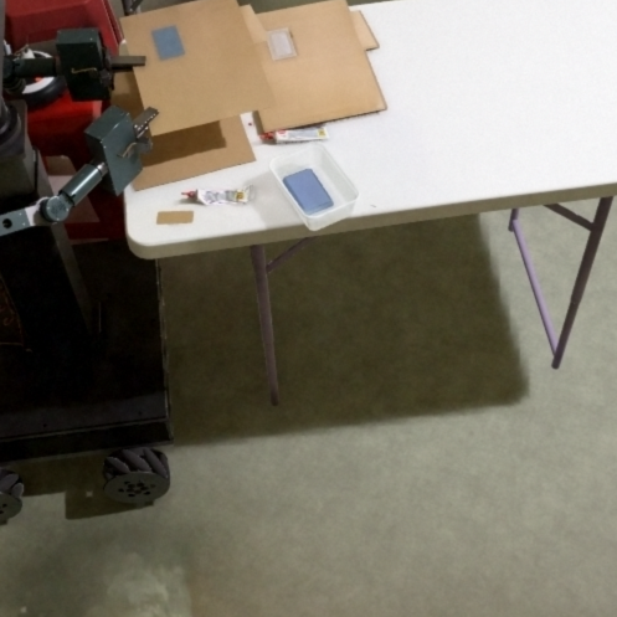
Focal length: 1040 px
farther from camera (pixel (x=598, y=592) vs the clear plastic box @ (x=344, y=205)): pixel (x=598, y=592)
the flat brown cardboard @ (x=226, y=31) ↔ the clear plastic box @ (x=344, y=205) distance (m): 0.50
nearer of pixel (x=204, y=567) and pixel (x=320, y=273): pixel (x=204, y=567)
